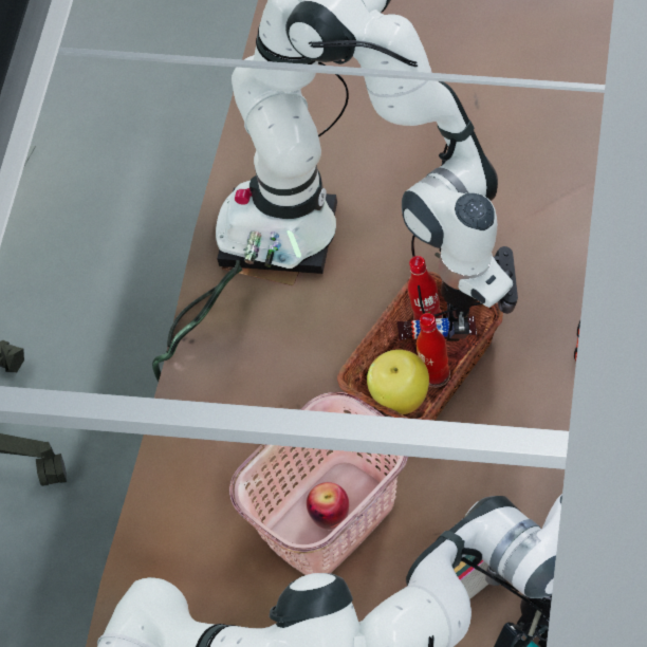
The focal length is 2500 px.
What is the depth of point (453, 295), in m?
4.351
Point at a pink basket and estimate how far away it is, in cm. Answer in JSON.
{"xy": [299, 551], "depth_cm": 410.4}
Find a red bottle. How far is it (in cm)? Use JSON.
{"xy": [433, 350], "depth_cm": 435.8}
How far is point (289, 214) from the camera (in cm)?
453.8
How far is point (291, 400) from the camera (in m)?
4.488
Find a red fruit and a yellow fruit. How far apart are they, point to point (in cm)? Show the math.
Red fruit: pixel (331, 506), depth ~ 425.1 cm
Yellow fruit: pixel (401, 390), depth ~ 434.6 cm
Difference in the image plane ~ 22.8 cm
Depth difference = 434.6 - 425.1 = 9.5 cm
Distance = sqrt(difference in the image plane**2 + depth difference**2) = sqrt(22.8**2 + 9.5**2) = 24.7 cm
